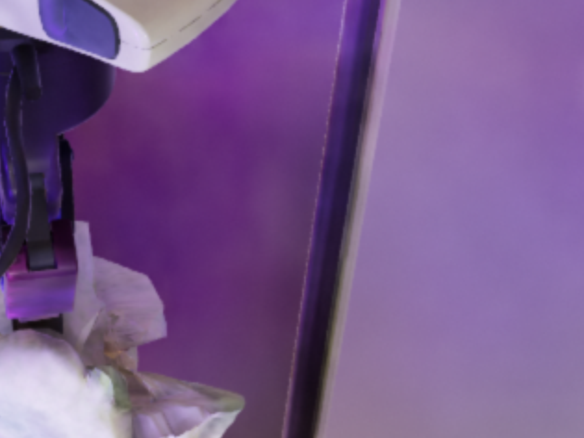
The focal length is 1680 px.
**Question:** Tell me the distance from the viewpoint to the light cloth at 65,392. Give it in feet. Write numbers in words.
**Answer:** two feet

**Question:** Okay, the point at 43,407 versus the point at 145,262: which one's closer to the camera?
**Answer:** the point at 43,407

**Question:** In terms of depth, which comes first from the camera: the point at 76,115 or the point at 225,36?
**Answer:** the point at 76,115

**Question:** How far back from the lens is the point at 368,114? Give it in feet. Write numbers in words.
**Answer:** five feet

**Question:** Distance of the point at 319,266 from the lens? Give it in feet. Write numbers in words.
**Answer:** five feet

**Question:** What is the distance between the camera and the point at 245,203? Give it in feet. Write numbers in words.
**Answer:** five feet

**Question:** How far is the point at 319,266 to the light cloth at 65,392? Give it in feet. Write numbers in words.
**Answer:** three feet

